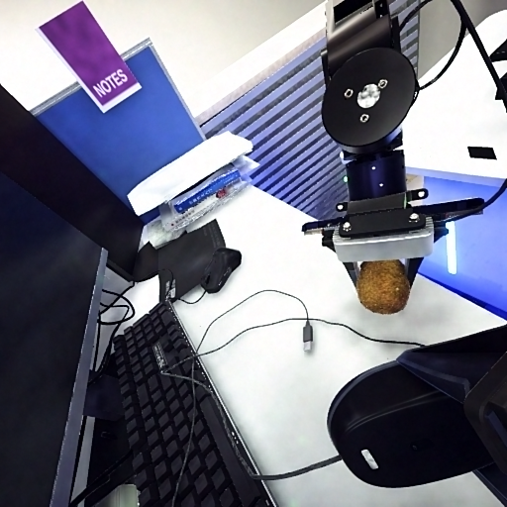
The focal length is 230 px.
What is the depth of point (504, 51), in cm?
53.7
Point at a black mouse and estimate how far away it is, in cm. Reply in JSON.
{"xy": [232, 257], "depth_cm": 48.9}
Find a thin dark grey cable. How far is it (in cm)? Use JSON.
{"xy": [308, 343], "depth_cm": 31.7}
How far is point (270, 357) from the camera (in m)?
0.34
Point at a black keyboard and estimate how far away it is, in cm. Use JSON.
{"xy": [169, 414], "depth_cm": 30.8}
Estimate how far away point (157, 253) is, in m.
0.69
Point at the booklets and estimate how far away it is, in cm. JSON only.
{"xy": [191, 219], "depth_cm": 70.8}
